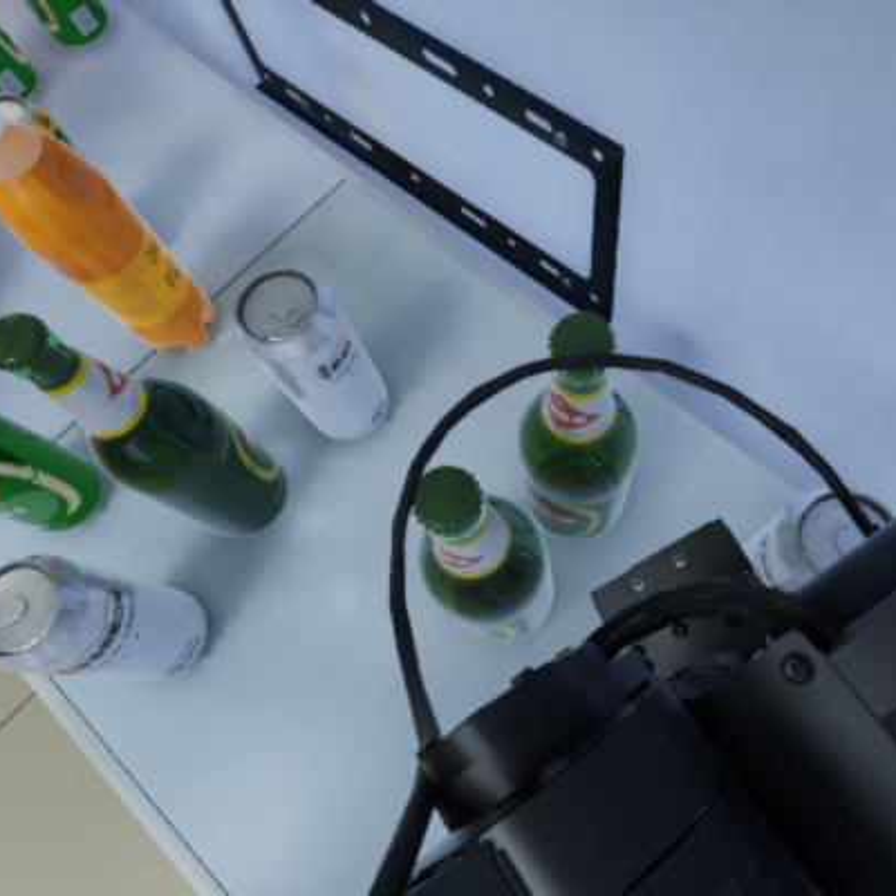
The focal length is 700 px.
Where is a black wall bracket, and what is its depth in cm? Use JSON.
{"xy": [525, 256], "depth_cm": 63.0}
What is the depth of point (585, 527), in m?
0.489
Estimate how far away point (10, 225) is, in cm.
45.1
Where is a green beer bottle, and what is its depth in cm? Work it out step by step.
Location: (189, 453)
Edge pixels: (117, 481), (183, 383)
Apparent span = sqrt((183 - 117)^2 + (481 - 383)^2) = 118 px
True span ≈ 7.1 cm
Depth = focal length * true span / apparent span = 700 * 7.1 / 118 = 42.1 cm
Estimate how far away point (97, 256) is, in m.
0.485
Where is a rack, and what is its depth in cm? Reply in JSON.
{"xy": [249, 101], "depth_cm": 72.5}
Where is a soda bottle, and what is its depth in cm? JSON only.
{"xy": [148, 287], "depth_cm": 53.4}
